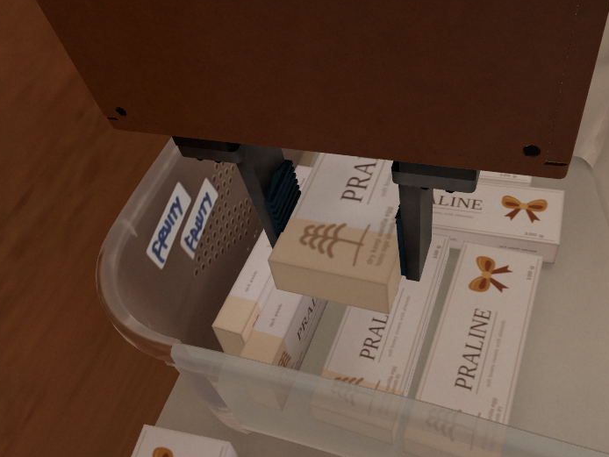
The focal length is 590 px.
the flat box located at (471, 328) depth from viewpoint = 15.0 inches.
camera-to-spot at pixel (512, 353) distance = 14.4 inches.
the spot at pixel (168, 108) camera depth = 7.9 inches.
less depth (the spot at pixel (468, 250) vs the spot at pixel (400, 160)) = The spot at pixel (400, 160).
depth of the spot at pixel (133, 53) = 7.3 inches.
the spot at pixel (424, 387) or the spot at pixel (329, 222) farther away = The spot at pixel (424, 387).
